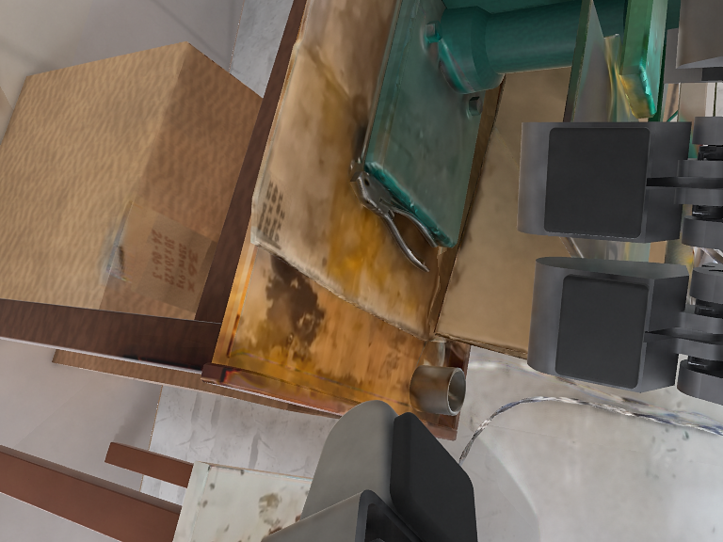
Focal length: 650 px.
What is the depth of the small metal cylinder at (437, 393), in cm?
87.1
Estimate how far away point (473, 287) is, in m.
0.91
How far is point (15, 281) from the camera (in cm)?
101.1
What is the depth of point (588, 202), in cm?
12.5
